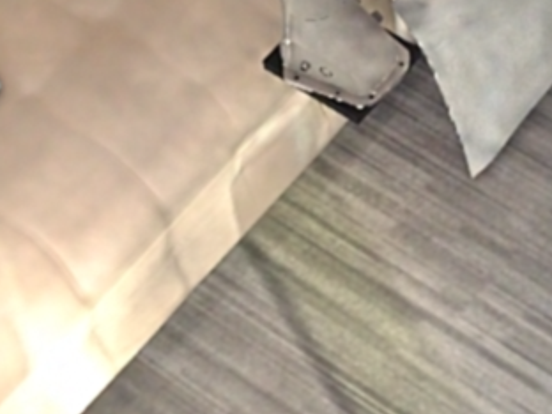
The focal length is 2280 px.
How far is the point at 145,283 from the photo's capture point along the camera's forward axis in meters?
3.890

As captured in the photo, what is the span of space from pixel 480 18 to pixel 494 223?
0.381 metres

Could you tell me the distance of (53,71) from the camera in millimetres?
3914

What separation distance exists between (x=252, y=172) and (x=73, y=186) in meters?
0.378

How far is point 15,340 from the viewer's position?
3680 mm

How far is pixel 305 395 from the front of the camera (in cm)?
396.7

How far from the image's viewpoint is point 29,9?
3.989 m

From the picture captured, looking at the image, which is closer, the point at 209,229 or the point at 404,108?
the point at 209,229

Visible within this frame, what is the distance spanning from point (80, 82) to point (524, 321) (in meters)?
0.879

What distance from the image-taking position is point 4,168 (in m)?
3.810

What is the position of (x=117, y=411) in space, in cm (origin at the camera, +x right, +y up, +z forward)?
(-27.8, -35.8, 399.3)

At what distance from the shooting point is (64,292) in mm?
3721

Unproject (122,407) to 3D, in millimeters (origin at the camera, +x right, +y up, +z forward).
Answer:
(-268, -352, 3995)

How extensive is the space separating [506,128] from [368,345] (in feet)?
1.581

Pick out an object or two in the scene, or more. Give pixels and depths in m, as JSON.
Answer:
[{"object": "light grey cloth", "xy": [490, 36], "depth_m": 4.025}]

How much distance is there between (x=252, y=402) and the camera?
397.1cm
